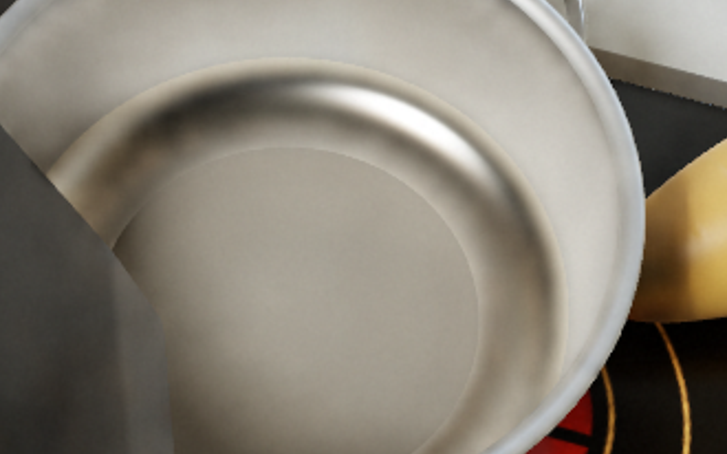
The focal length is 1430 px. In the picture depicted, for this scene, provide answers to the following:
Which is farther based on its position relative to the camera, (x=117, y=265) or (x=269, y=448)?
(x=269, y=448)

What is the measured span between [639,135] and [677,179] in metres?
0.035

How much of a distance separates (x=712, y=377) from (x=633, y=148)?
62 mm

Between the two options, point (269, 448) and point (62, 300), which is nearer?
point (62, 300)

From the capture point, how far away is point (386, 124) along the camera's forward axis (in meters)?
0.308

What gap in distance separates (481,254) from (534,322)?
19 mm

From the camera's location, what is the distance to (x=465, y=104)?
0.298m

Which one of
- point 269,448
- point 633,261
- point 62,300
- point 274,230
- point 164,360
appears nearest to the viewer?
point 62,300

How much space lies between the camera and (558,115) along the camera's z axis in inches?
10.63

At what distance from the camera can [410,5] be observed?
283 millimetres

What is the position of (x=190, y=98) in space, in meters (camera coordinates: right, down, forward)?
(-0.037, -0.027, 0.306)

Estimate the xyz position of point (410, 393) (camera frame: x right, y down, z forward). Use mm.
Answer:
(9, 32, 280)

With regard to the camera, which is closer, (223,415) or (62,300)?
(62,300)

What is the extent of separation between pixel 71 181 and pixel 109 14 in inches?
1.54

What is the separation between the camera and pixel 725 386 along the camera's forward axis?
0.285 meters

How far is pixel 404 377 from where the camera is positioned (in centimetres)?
28.2

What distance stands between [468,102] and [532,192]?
23mm

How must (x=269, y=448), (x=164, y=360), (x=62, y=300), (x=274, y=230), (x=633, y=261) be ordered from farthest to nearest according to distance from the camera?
(x=274, y=230) → (x=269, y=448) → (x=633, y=261) → (x=164, y=360) → (x=62, y=300)

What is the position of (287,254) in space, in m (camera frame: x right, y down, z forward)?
(-0.015, 0.006, 0.293)

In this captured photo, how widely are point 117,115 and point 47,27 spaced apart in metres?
0.040

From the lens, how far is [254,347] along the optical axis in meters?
0.283

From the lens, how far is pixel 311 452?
27.4 cm

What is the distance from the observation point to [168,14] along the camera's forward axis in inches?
11.20
